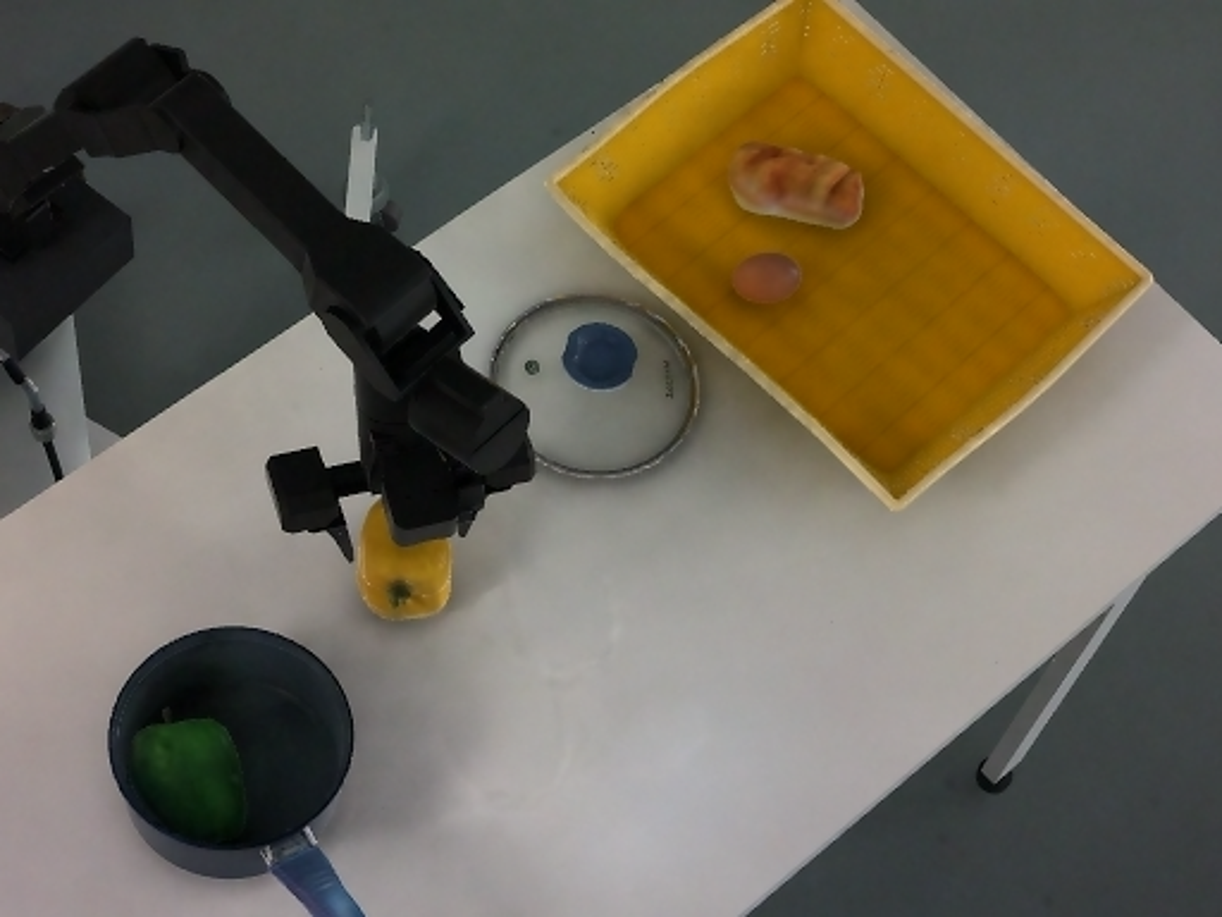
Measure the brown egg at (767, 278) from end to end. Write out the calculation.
Physical size ≈ 5.6 cm
Edges: (733, 278), (801, 278)
Apparent size = 801 − 733 = 68 px
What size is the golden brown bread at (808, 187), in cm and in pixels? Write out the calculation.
Physical size ≈ 11.9 cm
Edges: (728, 171), (863, 198)
Apparent size = √((863 − 728)² + (198 − 171)²) = 138 px
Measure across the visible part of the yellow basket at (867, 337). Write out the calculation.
Physical size ≈ 41.6 cm
Edges: (671, 74), (1033, 402)
Apparent size = √((1033 − 671)² + (402 − 74)²) = 488 px
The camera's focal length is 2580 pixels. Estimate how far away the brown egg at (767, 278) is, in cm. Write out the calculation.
Depth = focal length × physical size ÷ apparent size = 2580 × 5.6 ÷ 68 = 212.5 cm
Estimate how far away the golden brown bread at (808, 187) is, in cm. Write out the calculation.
Depth = focal length × physical size ÷ apparent size = 2580 × 11.9 ÷ 138 = 222.5 cm
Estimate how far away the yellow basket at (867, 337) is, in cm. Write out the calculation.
Depth = focal length × physical size ÷ apparent size = 2580 × 41.6 ÷ 488 = 219.9 cm
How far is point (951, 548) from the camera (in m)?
2.079
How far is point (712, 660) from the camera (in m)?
2.009
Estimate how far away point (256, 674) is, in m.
1.939
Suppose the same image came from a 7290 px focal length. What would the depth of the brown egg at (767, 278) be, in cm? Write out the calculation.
Depth = focal length × physical size ÷ apparent size = 7290 × 5.6 ÷ 68 = 600.4 cm
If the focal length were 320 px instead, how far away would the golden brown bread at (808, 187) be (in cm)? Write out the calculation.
Depth = focal length × physical size ÷ apparent size = 320 × 11.9 ÷ 138 = 27.6 cm
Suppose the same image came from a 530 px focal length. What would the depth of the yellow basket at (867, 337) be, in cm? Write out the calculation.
Depth = focal length × physical size ÷ apparent size = 530 × 41.6 ÷ 488 = 45.2 cm
